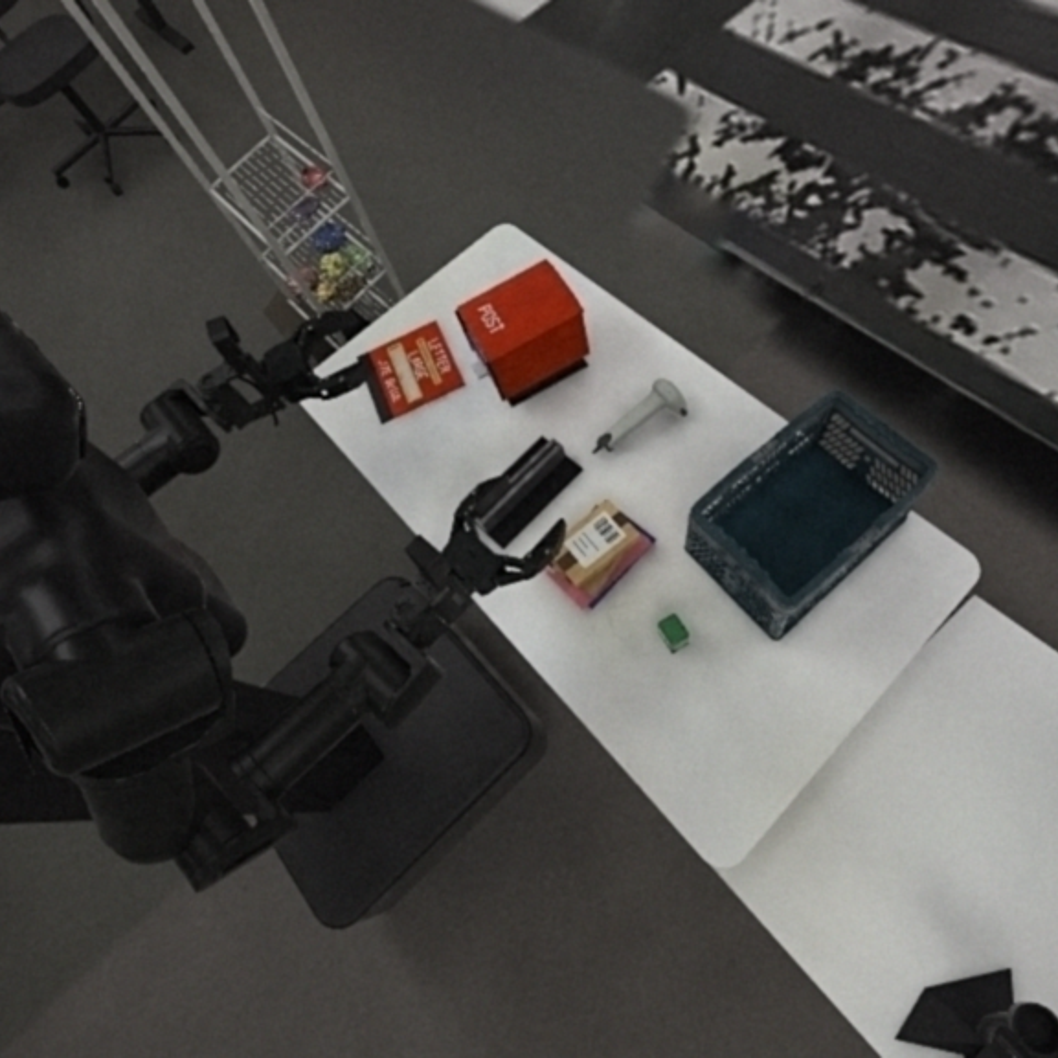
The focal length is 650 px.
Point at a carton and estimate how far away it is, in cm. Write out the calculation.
Location: (596, 533)
Endpoints: (561, 569), (625, 518)
Size in pixels = √((625 − 561)² + (569 − 518)²) = 82 px
Physical size ≈ 13.6 cm
Distance = focal length × physical size ÷ size in pixels = 650 × 13.6 ÷ 82 = 107.8 cm
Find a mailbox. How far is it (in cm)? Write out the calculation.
Location: (511, 349)
Endpoints: (498, 285), (553, 385)
Size in pixels = √((553 − 498)² + (385 − 285)²) = 114 px
Physical size ≈ 21.3 cm
Distance = focal length × physical size ÷ size in pixels = 650 × 21.3 ÷ 114 = 121.4 cm
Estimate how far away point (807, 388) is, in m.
2.03
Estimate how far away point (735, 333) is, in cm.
216.0
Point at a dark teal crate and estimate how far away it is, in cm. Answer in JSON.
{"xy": [807, 507], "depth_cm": 108.6}
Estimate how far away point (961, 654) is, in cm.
99.2
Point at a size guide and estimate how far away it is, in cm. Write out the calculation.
Location: (388, 384)
Endpoints: (369, 390), (449, 352)
Size in pixels = √((449 − 369)² + (390 − 352)²) = 89 px
Physical size ≈ 18.6 cm
Distance = focal length × physical size ÷ size in pixels = 650 × 18.6 ÷ 89 = 135.8 cm
